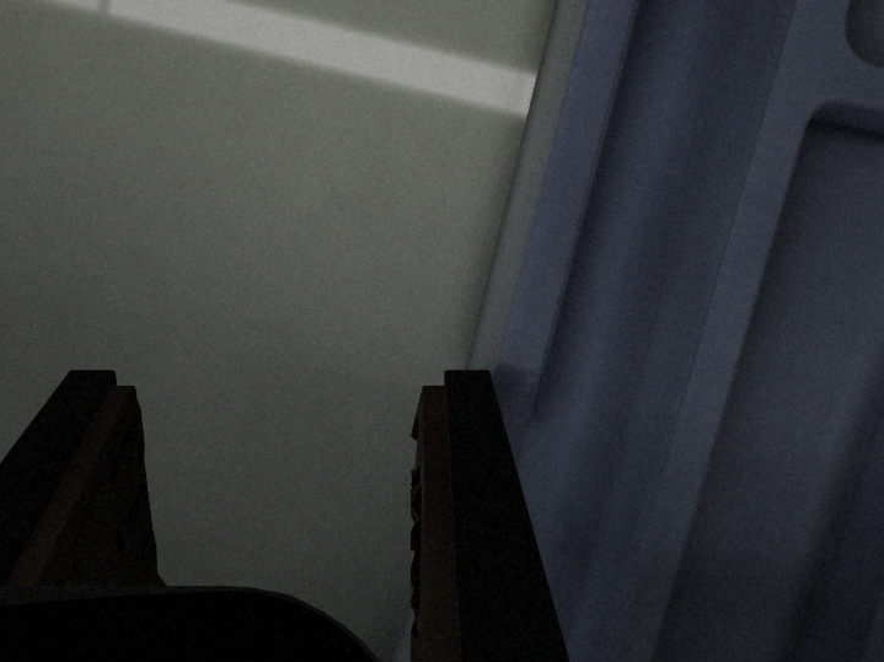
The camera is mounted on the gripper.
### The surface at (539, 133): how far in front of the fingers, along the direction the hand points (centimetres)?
12.3 cm

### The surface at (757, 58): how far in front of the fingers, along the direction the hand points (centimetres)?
12.4 cm

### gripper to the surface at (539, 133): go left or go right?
right

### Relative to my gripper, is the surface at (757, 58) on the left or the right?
right

